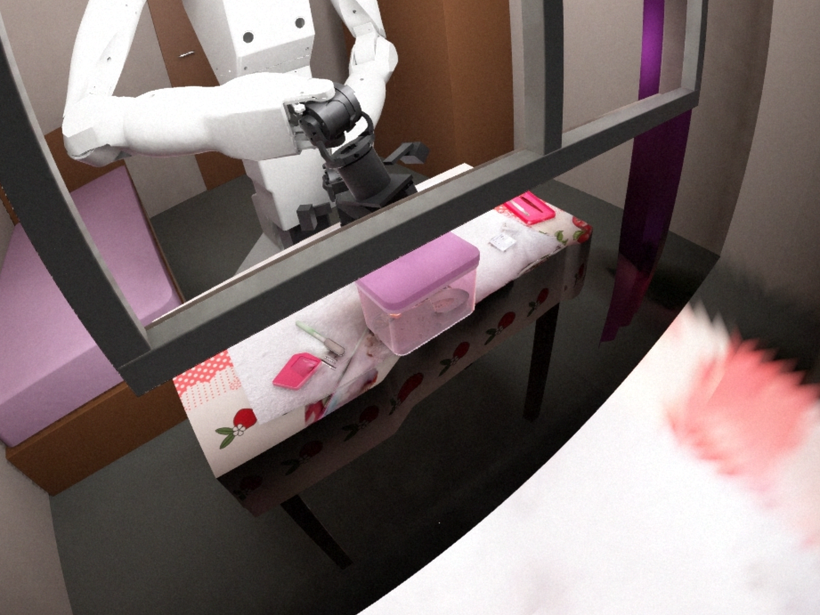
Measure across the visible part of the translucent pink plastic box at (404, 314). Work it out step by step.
Physical size ≈ 17.7 cm
Opposite edges: (365, 321), (474, 303)
Apparent size = √((474 − 365)² + (321 − 303)²) = 110 px
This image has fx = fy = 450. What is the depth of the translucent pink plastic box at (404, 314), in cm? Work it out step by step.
Depth = focal length × physical size ÷ apparent size = 450 × 17.7 ÷ 110 = 72.4 cm
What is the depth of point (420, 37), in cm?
211.1
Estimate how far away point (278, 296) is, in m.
0.36
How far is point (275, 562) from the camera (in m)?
1.07
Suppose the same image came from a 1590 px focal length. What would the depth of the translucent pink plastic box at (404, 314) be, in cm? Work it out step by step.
Depth = focal length × physical size ÷ apparent size = 1590 × 17.7 ÷ 110 = 255.8 cm
